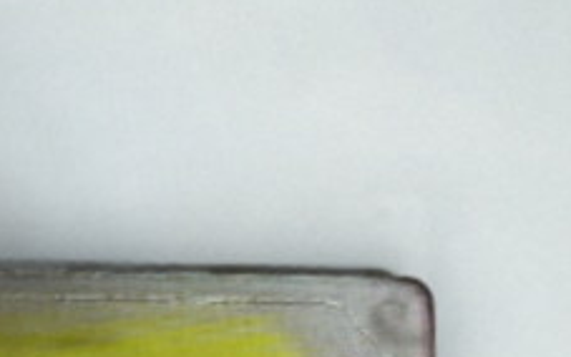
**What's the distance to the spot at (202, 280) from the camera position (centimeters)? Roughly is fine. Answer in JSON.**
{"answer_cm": 14}

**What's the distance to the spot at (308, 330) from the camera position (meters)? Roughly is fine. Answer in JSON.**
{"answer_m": 0.14}

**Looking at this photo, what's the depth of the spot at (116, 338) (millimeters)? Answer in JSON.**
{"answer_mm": 133}

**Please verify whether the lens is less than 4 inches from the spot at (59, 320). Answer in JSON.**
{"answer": false}

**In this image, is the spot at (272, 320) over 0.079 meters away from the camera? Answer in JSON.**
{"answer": true}

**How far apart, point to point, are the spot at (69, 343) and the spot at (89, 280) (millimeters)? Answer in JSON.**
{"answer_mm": 6}

